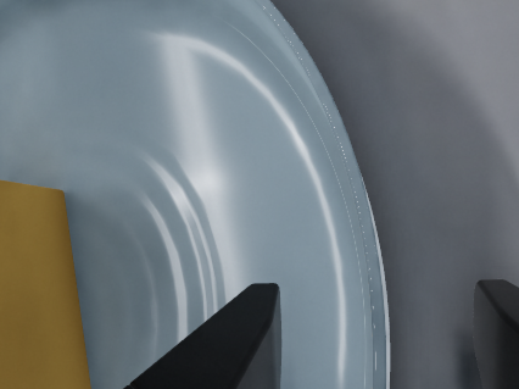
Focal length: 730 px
(1) What's the along-axis gap between the gripper tips and the spot at (27, 83)? Give it in centimeters. Just the number.
Solution: 9.0
(2) camera image wise should i go up or down to be aiming at the spot at (295, 133)
Solution: up
(3) How far must the arm move sideways so the gripper is aligned with the spot at (295, 133)? Give it in centimeters. Just the number. Use signs: + is right.
Solution: -1.3
(4) What forward distance along the tool axis separates the fingertips from the spot at (295, 133)? Give it in centimeters. Just the number.
Solution: 4.3
(5) lateral offset of the spot at (27, 83) from the gripper fingers? Give it in centimeters. Just the number. Use signs: + is right.
Solution: -8.4
